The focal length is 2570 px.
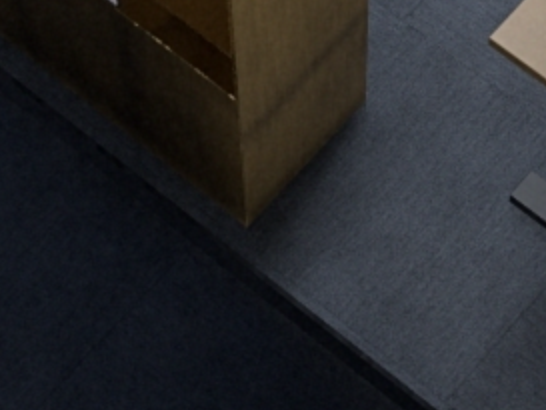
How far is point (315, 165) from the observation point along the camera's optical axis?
17.143 feet

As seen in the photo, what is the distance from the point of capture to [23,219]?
17.024 ft

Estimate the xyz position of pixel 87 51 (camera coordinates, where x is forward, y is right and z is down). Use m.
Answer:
(5.044, -0.366, -0.303)

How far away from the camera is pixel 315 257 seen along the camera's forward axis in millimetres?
5141

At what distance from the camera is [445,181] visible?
5.204 metres

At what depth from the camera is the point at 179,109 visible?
491.7 cm

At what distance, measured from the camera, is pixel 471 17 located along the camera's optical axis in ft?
17.585

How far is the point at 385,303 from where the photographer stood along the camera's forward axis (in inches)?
200.65

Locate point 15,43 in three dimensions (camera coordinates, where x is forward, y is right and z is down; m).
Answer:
(5.334, -0.537, -0.337)

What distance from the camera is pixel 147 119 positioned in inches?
200.74

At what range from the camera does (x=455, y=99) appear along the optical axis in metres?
5.281
